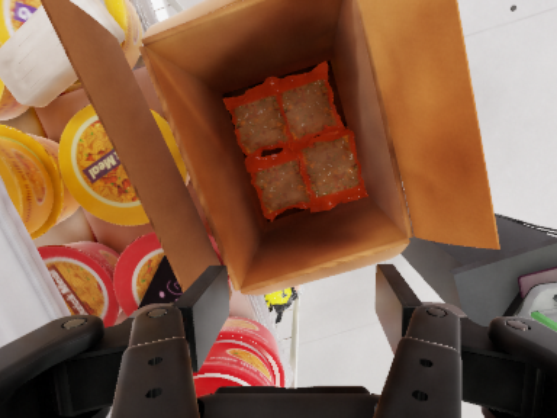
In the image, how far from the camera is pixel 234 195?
0.53 m

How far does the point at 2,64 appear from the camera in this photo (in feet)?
1.24

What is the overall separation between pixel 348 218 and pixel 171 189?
319 mm

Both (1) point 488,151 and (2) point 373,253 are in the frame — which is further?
(1) point 488,151

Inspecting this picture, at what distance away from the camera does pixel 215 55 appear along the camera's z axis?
45.5 centimetres

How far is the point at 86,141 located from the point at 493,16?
1074mm

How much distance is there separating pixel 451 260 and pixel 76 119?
0.55m

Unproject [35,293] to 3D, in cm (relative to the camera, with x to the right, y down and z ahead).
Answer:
(-12.0, 4.3, 17.0)

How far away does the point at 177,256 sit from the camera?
283 mm

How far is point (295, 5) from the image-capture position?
0.36 meters

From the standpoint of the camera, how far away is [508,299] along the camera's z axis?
0.31 metres

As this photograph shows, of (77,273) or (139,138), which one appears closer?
(139,138)

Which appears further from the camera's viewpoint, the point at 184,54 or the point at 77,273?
the point at 77,273

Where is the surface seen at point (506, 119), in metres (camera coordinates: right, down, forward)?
(0.703, -0.274, 0.890)

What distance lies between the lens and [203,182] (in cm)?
39.6

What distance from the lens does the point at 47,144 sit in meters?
0.45

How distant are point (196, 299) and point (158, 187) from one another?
21.3 centimetres
